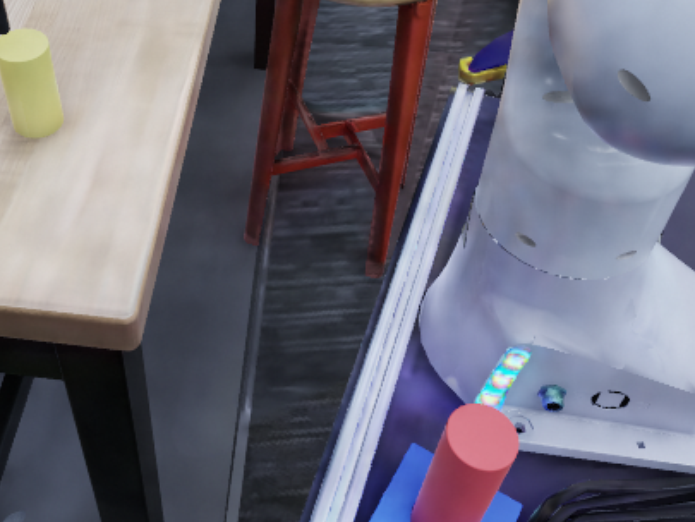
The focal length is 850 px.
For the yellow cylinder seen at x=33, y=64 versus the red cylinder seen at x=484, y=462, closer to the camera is the red cylinder.
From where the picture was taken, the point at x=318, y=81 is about 218.5 cm away.
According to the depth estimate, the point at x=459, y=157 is 76.1 cm from the camera.
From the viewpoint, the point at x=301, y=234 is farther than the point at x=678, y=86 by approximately 154.0 cm.
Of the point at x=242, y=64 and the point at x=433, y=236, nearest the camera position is the point at x=433, y=236.
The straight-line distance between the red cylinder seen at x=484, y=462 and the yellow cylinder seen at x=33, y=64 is 38.3 cm.
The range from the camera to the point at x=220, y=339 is 167.7 cm.
